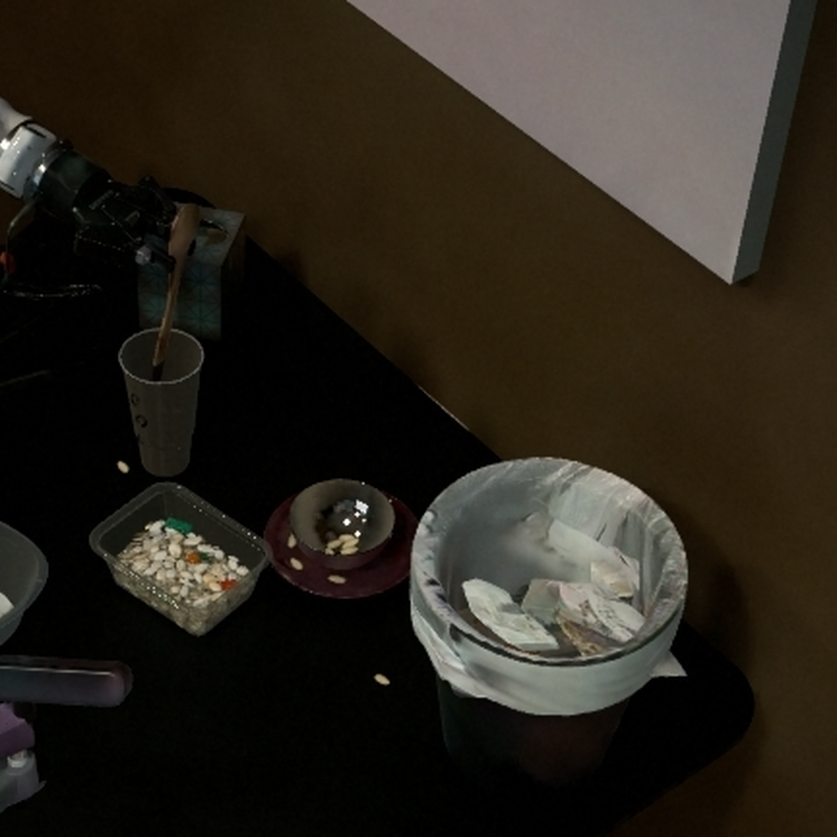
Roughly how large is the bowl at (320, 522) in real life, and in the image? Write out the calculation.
Physical span ~ 12.2 cm
Opposite edges: (291, 524), (395, 524)
Span in the image = 395 - 291 = 104 px
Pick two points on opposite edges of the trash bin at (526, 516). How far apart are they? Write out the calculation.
Physical span ~ 36.1 cm
Opposite edges: (549, 457), (549, 797)
Span in the image = 797 - 457 = 340 px
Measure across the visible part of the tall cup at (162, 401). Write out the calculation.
Physical span ~ 8.2 cm
Opposite edges: (128, 398), (197, 406)
Span in the image = sqrt((197 - 128)**2 + (406 - 398)**2) = 69 px
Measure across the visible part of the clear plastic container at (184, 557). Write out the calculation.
Physical span ~ 18.1 cm
Opposite edges: (114, 511), (245, 598)
Span in the image = sqrt((245 - 114)**2 + (598 - 511)**2) = 157 px
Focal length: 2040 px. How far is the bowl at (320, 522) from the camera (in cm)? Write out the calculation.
Depth = focal length * physical span / span in the image = 2040 * 12.2 / 104 = 239.3 cm
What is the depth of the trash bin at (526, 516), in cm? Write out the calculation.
Depth = focal length * physical span / span in the image = 2040 * 36.1 / 340 = 216.6 cm
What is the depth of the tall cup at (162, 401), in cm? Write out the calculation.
Depth = focal length * physical span / span in the image = 2040 * 8.2 / 69 = 242.4 cm
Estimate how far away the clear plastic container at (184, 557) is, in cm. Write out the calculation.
Depth = focal length * physical span / span in the image = 2040 * 18.1 / 157 = 235.2 cm
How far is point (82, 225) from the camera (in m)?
2.24
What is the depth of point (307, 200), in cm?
267.5
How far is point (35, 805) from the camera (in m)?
2.12
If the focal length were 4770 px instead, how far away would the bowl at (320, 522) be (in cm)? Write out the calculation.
Depth = focal length * physical span / span in the image = 4770 * 12.2 / 104 = 559.6 cm
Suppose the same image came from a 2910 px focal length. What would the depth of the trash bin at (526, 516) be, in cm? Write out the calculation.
Depth = focal length * physical span / span in the image = 2910 * 36.1 / 340 = 309.0 cm
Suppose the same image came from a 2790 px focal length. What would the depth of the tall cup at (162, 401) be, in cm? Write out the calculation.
Depth = focal length * physical span / span in the image = 2790 * 8.2 / 69 = 331.6 cm
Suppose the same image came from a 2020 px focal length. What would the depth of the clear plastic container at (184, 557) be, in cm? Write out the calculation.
Depth = focal length * physical span / span in the image = 2020 * 18.1 / 157 = 232.9 cm
